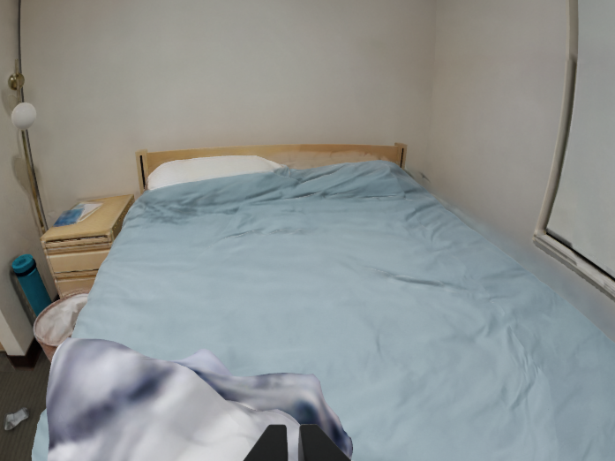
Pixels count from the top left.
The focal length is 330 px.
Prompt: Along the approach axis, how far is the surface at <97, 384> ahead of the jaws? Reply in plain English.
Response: 1.5 cm in the pointing direction.

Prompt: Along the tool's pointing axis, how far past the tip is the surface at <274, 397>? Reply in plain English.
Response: Around 4.4 cm forward.

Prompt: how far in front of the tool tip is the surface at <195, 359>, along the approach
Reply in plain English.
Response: Approx. 7.1 cm.

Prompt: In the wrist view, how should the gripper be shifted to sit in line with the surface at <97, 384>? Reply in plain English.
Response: 5.7 cm to the left and 0.3 cm up should do it.

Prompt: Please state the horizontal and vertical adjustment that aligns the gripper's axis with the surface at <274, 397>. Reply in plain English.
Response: To center the surface at <274, 397> on the tool axis, the gripper moves 0.4 cm to the left and 1.7 cm down.

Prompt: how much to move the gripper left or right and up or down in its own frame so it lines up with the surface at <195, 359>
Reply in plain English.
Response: To line the gripper up with the surface at <195, 359> in its own frame, it should move 4.0 cm to the left and 1.6 cm down.

